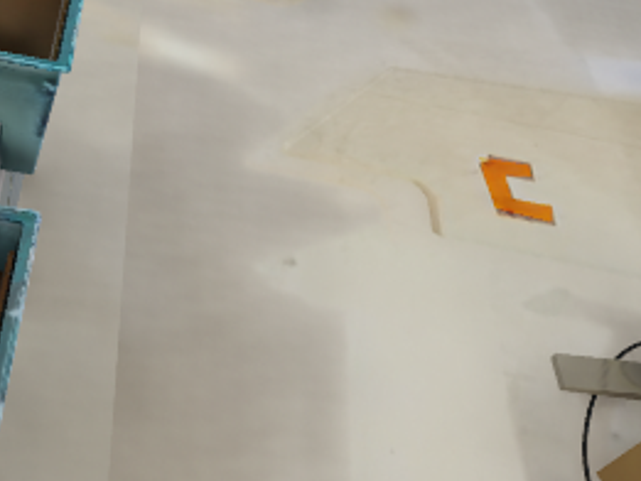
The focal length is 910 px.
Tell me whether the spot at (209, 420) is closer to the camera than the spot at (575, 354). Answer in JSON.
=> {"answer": true}
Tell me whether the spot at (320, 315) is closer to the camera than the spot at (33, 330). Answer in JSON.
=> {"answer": false}
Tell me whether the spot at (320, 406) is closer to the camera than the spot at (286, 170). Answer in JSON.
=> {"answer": true}
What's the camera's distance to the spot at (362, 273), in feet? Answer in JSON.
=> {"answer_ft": 5}
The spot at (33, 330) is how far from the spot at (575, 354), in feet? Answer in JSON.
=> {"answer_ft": 3}
